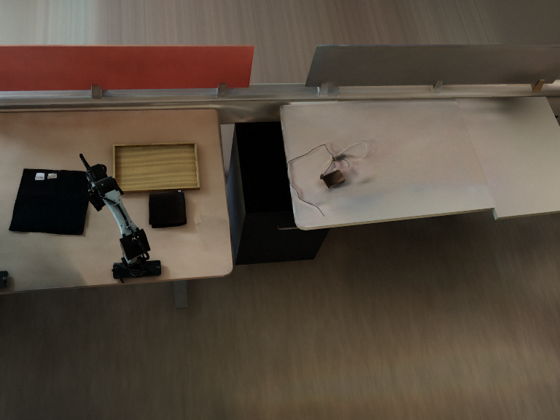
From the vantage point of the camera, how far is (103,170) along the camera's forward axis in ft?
7.092

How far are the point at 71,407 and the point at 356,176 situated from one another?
6.042 feet

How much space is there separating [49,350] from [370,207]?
1815mm

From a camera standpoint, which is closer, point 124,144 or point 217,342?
point 124,144

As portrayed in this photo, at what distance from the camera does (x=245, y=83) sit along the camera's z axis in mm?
2842

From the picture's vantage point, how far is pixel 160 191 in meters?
2.628

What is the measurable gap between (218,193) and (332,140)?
662 mm

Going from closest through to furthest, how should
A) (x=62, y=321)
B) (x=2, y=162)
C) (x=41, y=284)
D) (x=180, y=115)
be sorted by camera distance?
(x=41, y=284) → (x=2, y=162) → (x=180, y=115) → (x=62, y=321)

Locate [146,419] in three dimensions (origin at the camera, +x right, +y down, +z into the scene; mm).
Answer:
(-677, 1066, 2884)

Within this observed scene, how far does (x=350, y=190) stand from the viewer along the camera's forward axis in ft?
9.092

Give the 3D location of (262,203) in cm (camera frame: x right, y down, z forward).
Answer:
(-8.5, -3.0, 271.1)

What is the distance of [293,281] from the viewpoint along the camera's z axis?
130.91 inches

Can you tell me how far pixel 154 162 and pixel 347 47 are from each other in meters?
1.066

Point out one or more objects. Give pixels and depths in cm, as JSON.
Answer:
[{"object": "small dark brown box", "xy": [329, 181], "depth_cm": 274.1}, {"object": "wooden tray wall", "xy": [181, 188], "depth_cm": 263.0}, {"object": "folded black towel", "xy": [175, 204], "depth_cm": 258.4}]

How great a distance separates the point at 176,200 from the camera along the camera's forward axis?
259.0 centimetres

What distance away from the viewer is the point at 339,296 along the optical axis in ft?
10.912

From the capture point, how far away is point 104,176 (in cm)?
212.7

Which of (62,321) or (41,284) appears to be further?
(62,321)
